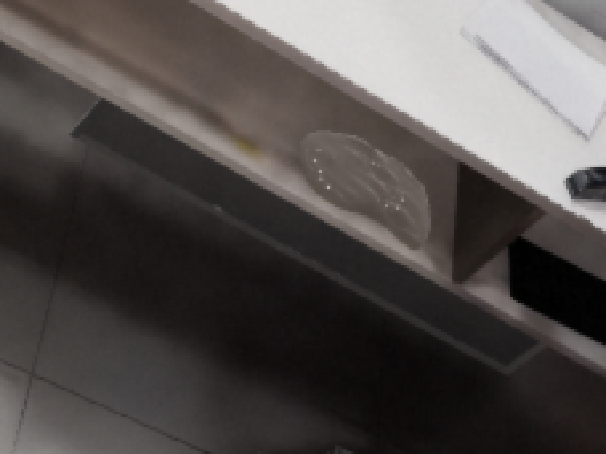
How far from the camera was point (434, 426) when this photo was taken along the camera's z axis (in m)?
2.850

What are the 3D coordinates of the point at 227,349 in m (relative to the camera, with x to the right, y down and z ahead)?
(-0.119, 0.191, 2.670)

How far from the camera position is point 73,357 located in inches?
97.68

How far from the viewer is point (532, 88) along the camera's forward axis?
226.0 cm

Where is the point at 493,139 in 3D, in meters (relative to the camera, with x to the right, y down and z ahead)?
(0.242, -0.112, 2.146)

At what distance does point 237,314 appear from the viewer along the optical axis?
2.726 metres

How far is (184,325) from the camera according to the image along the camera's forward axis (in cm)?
264.5

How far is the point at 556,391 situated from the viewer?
121.74 inches

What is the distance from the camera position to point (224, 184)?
2.758 m

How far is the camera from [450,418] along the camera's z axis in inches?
113.56

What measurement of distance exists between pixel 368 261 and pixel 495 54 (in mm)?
680

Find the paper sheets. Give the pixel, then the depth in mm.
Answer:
(564, 75), 2323 mm

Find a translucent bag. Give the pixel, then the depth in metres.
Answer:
[354,173], 2.277 metres

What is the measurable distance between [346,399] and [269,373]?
0.150 meters

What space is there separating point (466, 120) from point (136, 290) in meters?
0.715

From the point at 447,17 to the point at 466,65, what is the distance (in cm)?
8.1
